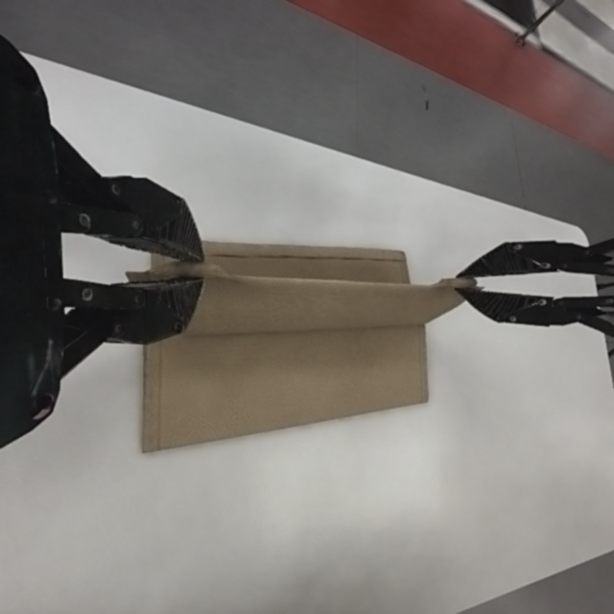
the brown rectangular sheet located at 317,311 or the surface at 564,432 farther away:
the surface at 564,432
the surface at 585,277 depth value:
58.4 centimeters
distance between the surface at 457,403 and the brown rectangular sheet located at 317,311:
27.6 centimeters
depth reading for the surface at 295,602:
28.6 centimeters
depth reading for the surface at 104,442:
25.1 centimeters
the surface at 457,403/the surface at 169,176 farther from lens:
the surface at 457,403
